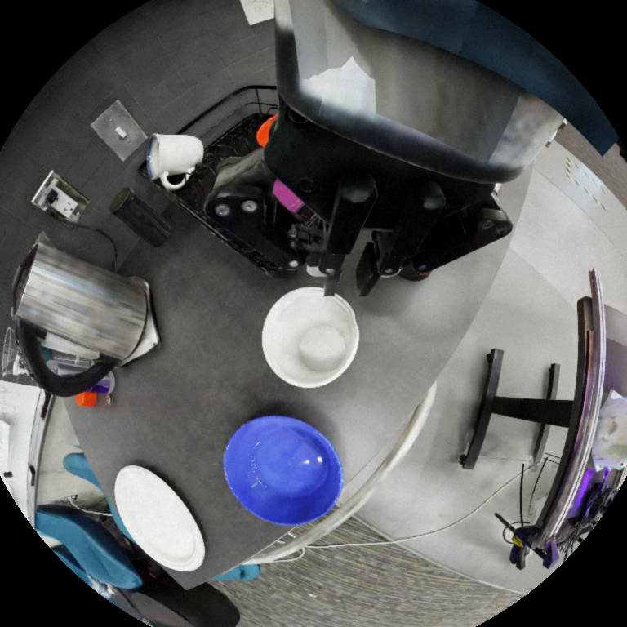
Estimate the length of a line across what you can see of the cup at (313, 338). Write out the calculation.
Actual size ≈ 7.7 cm
Edges: (265, 319), (354, 355)
Size in pixels = √((354 - 265)² + (355 - 319)²) = 96 px
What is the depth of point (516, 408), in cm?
66.8
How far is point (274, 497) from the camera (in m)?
0.248
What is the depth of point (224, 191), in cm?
7.2
